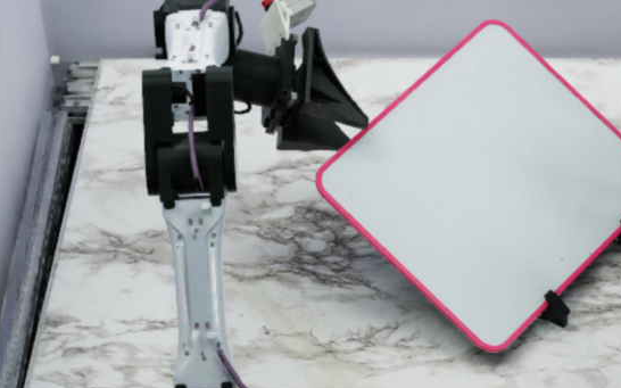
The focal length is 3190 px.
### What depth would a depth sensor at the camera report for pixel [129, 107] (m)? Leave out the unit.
3.84

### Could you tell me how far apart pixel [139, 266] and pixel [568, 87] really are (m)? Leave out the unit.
0.53

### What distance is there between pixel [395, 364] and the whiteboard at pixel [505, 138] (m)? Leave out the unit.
0.30

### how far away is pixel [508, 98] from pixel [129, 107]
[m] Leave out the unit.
0.50

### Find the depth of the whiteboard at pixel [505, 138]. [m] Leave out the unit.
3.57

